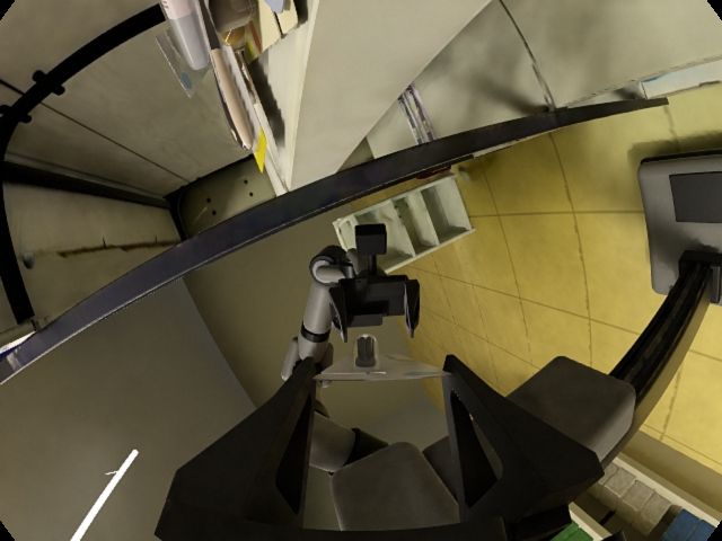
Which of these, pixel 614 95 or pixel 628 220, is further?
pixel 628 220

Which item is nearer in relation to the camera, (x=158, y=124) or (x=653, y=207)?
(x=158, y=124)

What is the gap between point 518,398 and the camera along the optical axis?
365 mm

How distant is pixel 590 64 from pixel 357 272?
492mm

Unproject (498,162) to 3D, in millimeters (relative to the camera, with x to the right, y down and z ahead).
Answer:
(786, -618, 1539)

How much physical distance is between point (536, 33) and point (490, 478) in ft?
1.814

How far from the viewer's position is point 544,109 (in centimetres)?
38.7

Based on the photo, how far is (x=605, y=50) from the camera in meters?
0.230

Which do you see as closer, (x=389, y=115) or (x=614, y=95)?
(x=614, y=95)

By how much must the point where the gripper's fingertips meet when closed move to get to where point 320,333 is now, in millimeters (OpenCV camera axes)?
(-91, 89, 493)

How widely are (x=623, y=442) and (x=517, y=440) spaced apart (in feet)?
1.869

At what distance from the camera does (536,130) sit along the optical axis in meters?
0.358

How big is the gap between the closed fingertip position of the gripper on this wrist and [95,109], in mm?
587

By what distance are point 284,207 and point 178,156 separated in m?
0.684

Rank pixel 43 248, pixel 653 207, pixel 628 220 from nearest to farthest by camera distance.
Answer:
pixel 43 248 → pixel 653 207 → pixel 628 220

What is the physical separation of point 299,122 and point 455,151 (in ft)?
0.886

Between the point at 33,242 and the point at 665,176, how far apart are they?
4.877 feet

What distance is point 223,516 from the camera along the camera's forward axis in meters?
0.040

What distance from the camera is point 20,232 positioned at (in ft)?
0.818

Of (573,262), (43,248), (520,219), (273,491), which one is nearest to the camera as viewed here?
(273,491)

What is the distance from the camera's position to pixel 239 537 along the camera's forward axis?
3.8cm

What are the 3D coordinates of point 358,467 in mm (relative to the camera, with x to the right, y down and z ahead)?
(-4, 254, 333)

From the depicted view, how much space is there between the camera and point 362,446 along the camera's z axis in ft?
1.310

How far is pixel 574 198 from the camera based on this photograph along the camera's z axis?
3.737ft

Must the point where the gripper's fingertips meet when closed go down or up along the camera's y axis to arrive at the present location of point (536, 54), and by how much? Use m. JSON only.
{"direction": "up", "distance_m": 0.386}

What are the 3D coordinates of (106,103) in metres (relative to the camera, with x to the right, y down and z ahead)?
(-0.427, -0.281, 0.324)

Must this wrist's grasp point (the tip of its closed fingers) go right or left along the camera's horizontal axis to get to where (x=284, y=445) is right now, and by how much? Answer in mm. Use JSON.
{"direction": "left", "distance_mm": 29}
